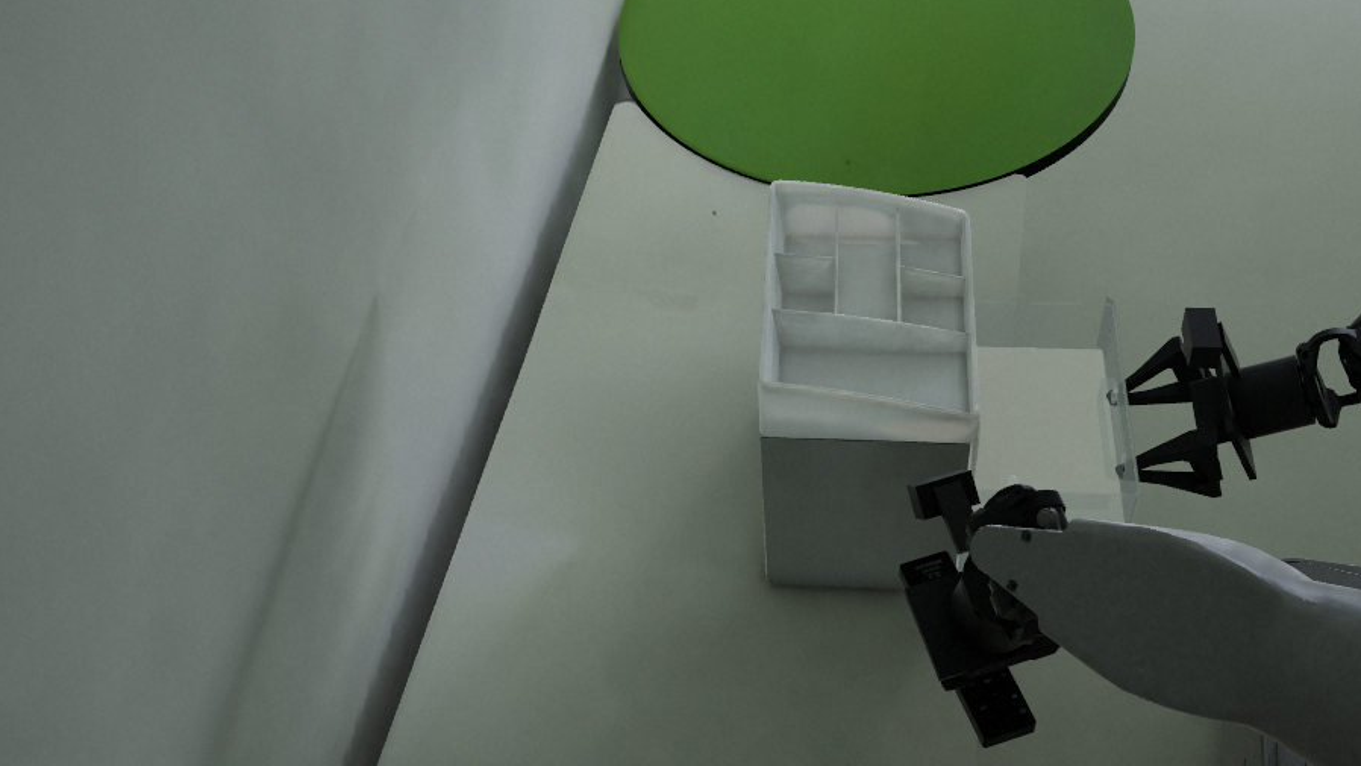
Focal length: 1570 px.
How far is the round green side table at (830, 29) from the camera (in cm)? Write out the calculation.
Physical size ~ 59.4 cm
Endpoints: (621, 11), (1131, 56)
Size in pixels = sqrt((1131 - 621)**2 + (56 - 11)**2) = 512 px
Depth = focal length * physical size / size in pixels = 1570 * 59.4 / 512 = 182.1 cm
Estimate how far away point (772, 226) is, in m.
1.248
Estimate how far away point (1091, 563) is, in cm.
88.0
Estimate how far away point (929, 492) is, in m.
1.093
